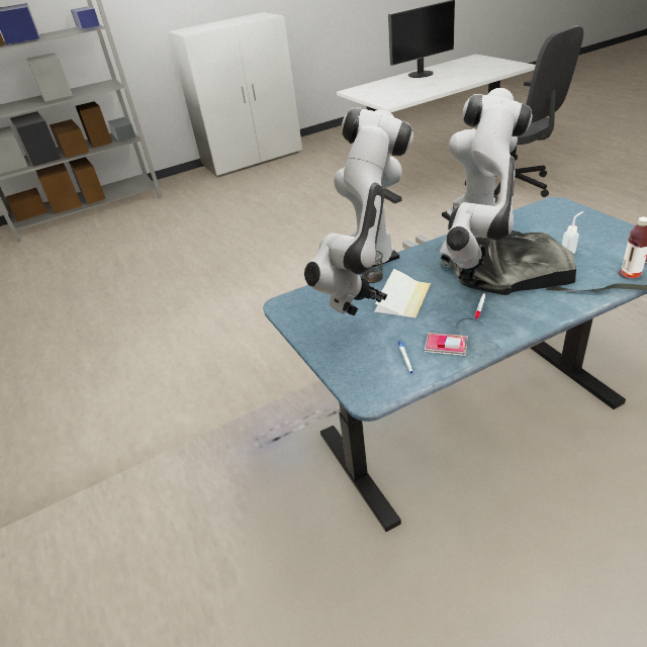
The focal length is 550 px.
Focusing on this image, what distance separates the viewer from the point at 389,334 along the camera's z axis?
1804 millimetres

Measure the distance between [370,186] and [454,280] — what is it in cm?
63.3

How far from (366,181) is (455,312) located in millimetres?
582

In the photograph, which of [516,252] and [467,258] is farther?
[516,252]

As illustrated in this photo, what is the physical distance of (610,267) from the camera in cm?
196.3

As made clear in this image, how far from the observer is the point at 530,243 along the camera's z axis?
6.583ft

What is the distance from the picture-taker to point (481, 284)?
193.8 cm

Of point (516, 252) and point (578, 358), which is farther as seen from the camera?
point (578, 358)

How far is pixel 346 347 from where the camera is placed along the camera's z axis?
5.825 feet

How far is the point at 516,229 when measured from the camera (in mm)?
2250

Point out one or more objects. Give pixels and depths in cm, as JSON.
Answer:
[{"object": "red flat case", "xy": [431, 337], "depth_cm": 175.1}, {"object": "red drink bottle", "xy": [635, 238], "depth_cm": 181.2}, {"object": "notebook", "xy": [407, 296], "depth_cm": 194.6}]

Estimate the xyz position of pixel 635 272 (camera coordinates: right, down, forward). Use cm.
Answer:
(106.9, -17.5, 187.6)

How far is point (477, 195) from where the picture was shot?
2.20 m

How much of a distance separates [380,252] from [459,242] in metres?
0.47

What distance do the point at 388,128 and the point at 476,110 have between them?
33.7 cm

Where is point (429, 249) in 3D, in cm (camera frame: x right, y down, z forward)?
(42.6, -30.0, 220.7)

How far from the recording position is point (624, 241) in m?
2.09

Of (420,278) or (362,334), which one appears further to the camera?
(420,278)
